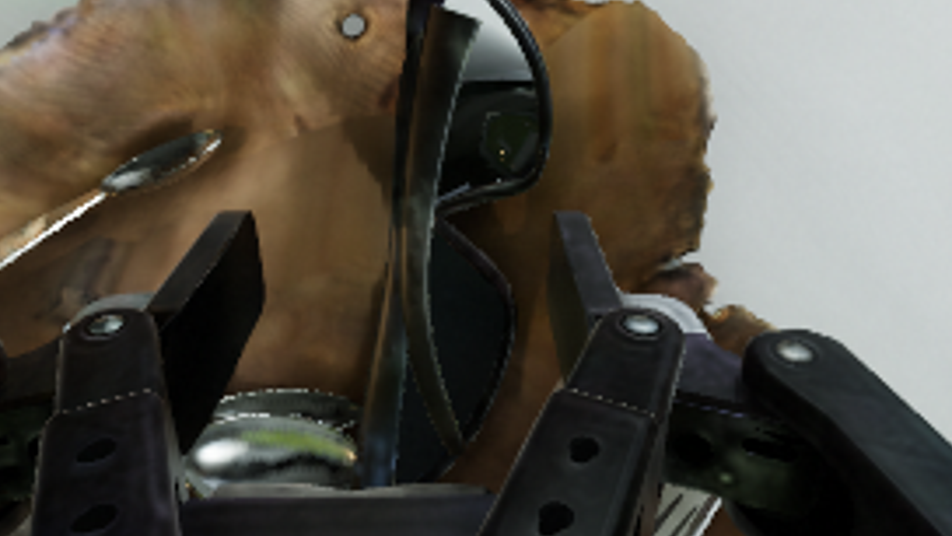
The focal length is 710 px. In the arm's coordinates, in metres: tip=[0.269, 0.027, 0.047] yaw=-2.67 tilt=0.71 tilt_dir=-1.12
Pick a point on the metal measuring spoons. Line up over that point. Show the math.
Metal measuring spoons: at (180, 155)
Going straight down, the gripper lands at: (409, 260)
Error right in the picture ≈ -0.069 m
Error up in the picture ≈ 0.037 m
Picture right, in the arm's axes = (cos(yaw), sin(yaw)) = (cos(-2.67), sin(-2.67)) = (-0.891, -0.454)
Picture up, in the arm's axes = (-sin(yaw), cos(yaw)) = (0.454, -0.891)
Move = error right × picture right + error up × picture up = -0.069 × (-0.891, -0.454) + 0.037 × (0.454, -0.891) = (0.078, -0.002) m
New position = tip + move = (0.269, 0.027) + (0.078, -0.002) = (0.347, 0.025) m
Length of the move = √(0.078² + (-0.002)²) = 0.078 m
Lined up to begin with (within 0.02 m)? 0.078 ≥ 0.02, so no
